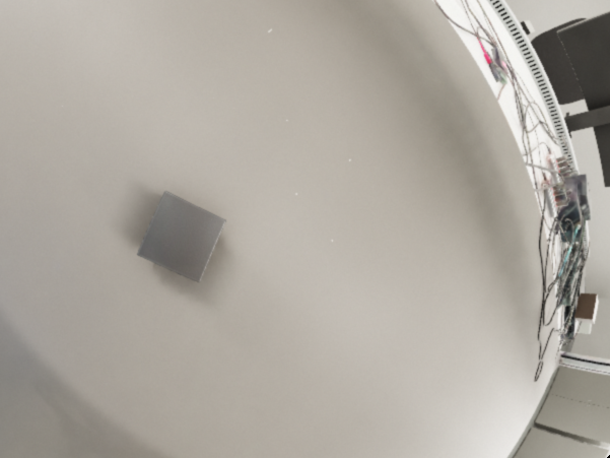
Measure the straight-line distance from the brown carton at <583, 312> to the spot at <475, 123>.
81.2 centimetres
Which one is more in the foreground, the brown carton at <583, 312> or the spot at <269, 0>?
the spot at <269, 0>
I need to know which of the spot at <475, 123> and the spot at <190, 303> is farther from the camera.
the spot at <475, 123>
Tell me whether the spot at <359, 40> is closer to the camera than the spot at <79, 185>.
no
